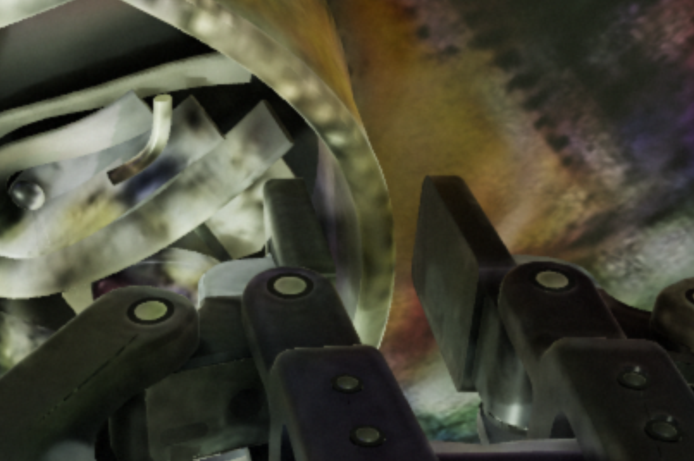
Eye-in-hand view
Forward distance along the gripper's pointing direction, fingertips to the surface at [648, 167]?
The surface at [648, 167] is 2.4 centimetres ahead.
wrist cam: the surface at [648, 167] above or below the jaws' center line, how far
About 0.1 centimetres up.
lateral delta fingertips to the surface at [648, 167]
6.3 centimetres right to line up with the surface at [648, 167].
